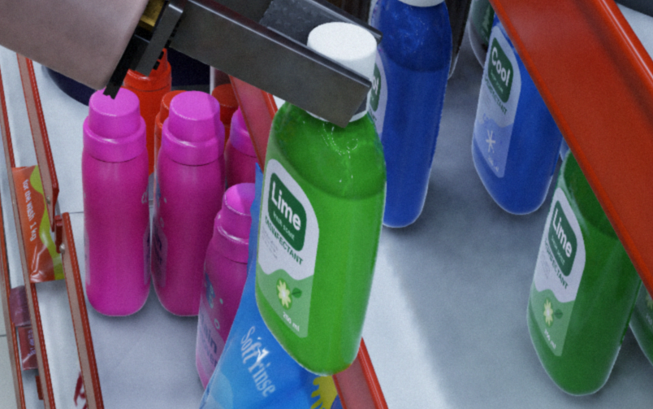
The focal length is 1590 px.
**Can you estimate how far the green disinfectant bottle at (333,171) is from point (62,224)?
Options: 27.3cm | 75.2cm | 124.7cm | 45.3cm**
75.2cm

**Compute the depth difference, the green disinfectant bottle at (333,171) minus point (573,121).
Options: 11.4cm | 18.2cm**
18.2cm

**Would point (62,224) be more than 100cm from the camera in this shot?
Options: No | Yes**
Yes

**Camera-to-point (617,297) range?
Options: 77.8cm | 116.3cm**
77.8cm

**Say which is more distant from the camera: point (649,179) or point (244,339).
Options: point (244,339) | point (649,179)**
point (244,339)

